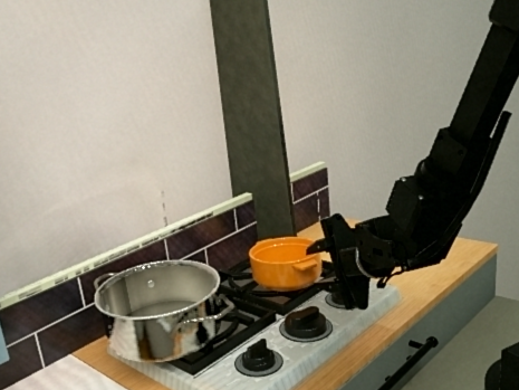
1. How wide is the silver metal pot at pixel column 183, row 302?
Somewhere near 134 mm.
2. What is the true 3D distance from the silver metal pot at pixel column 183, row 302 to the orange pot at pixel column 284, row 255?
It comes to 161 mm.
